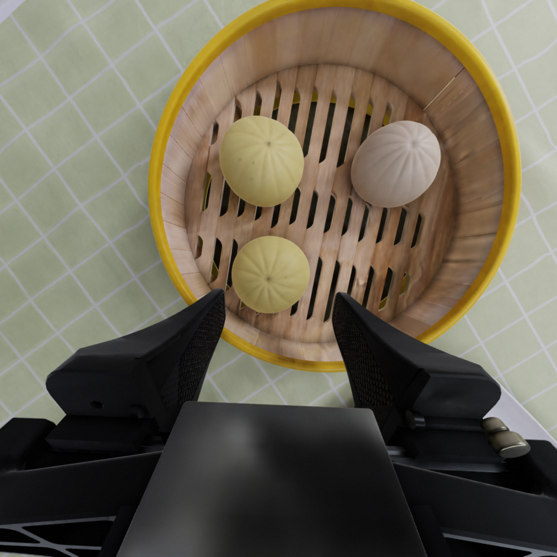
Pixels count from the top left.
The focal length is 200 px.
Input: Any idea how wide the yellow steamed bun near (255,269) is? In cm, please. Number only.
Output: 5.2
